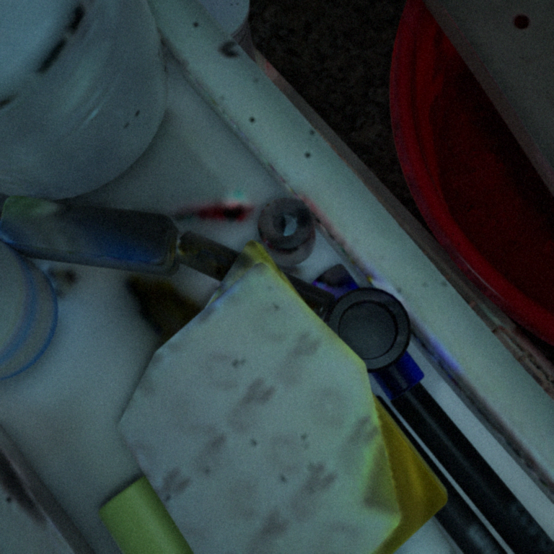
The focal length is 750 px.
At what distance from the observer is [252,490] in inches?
7.28

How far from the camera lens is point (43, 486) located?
212 mm

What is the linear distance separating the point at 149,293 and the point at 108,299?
12 millimetres

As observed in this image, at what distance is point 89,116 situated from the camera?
18.8cm

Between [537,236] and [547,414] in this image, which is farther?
[537,236]

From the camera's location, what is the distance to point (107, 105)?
0.19 metres

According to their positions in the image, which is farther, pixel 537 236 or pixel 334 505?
pixel 537 236

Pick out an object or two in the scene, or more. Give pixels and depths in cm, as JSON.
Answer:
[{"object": "black rod", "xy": [435, 437], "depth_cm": 20.0}, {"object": "small grey cylinder", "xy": [290, 226], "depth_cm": 20.6}, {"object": "whitish slab", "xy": [261, 406], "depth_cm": 18.6}]

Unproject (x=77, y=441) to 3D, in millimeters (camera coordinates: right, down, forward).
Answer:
(-57, 47, 216)

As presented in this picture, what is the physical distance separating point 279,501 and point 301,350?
37mm

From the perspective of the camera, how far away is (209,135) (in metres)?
0.23

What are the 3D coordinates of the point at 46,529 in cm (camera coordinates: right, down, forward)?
(-6.1, 6.7, 20.0)

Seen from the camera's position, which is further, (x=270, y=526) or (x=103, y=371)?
(x=103, y=371)

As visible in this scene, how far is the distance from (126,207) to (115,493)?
0.275ft

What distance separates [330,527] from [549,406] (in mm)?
68

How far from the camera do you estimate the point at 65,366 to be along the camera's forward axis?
0.723 feet

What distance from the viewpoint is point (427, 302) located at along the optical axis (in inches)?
8.12

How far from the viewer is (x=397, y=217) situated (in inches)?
17.90
